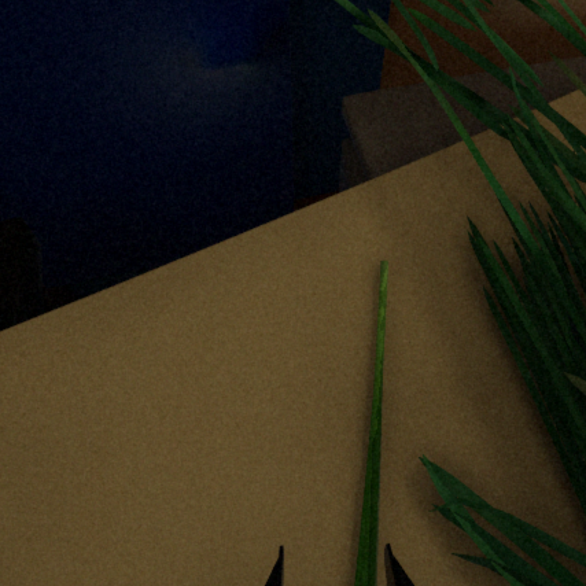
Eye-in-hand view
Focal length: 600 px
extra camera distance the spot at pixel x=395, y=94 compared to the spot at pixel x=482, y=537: 13.7 cm
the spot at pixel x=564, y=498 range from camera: 20.5 cm
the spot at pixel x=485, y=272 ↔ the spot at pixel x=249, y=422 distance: 11.2 cm
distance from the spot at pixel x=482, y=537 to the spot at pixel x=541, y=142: 14.9 cm
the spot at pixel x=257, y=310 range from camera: 24.3 cm
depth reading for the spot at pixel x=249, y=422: 22.3 cm
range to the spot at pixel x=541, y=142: 21.3 cm
